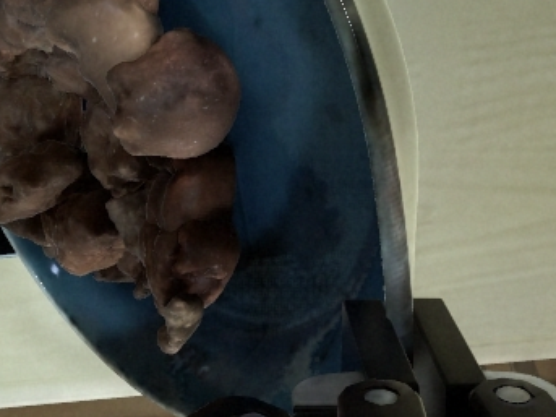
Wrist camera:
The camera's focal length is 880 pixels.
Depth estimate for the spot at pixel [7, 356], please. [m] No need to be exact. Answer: About 0.48 m from the camera.
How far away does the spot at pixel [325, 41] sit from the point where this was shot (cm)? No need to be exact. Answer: The spot at pixel [325, 41] sits about 19 cm away.
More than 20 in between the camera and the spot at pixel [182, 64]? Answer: Nope.
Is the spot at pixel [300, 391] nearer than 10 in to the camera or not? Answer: Yep.
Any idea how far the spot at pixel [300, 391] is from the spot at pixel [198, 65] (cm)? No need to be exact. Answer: Best guess: 10 cm.
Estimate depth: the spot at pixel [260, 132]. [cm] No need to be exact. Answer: It's roughly 22 cm from the lens.
